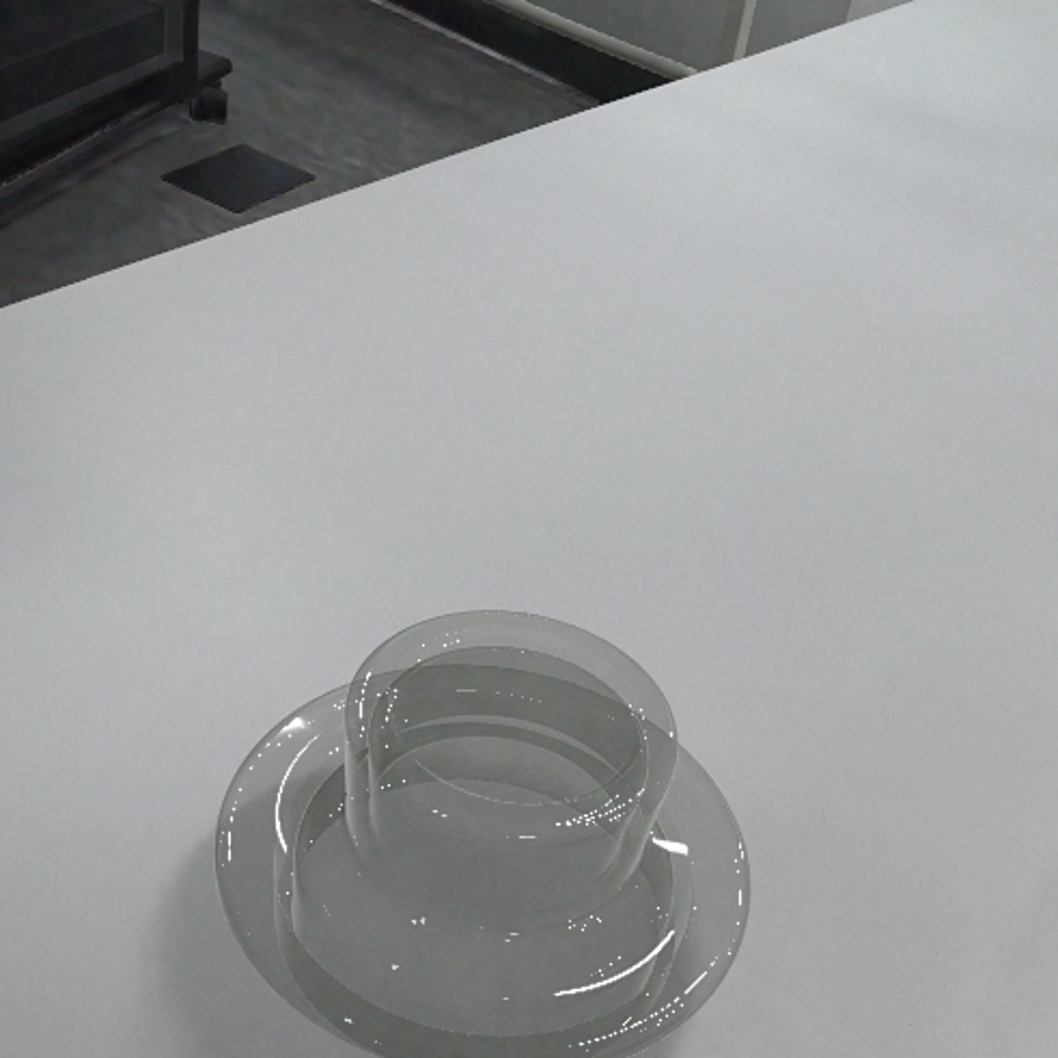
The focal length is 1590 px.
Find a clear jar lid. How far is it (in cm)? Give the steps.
Position in the image: (533, 794)
Edges: (274, 989), (680, 745)
Apparent size = √((680 − 274)² + (989 − 745)²) = 474 px
Real size ≈ 7.9 cm
Depth = focal length × real size / apparent size = 1590 × 7.9 / 474 = 26.5 cm
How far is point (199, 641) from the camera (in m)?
0.352
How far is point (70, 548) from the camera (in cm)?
36.6
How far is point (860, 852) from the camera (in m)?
0.343
